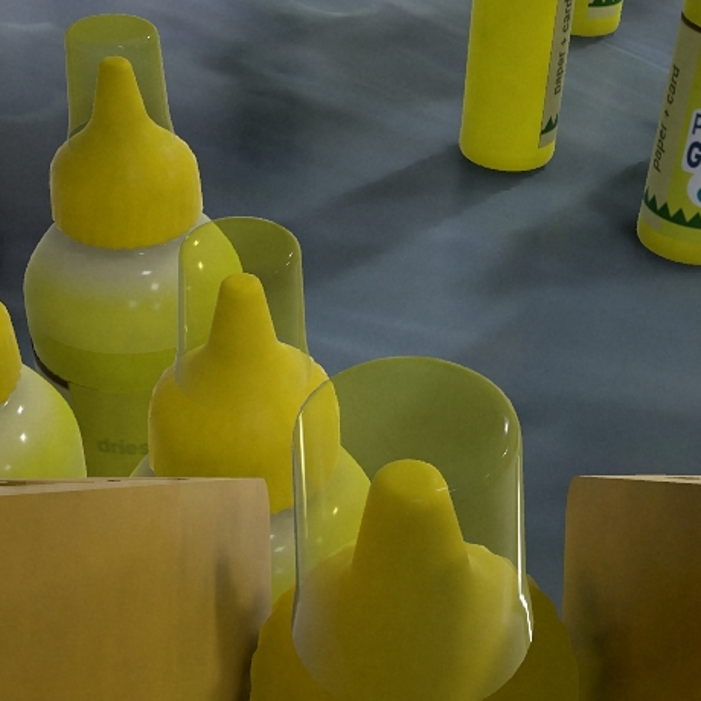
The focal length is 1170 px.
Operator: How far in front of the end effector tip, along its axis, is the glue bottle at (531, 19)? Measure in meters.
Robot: roughly 0.300 metres
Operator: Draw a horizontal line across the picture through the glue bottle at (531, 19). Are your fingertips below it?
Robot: yes
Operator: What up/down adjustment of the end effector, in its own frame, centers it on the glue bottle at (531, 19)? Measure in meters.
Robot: 0.036 metres up
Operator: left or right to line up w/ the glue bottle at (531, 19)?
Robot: right
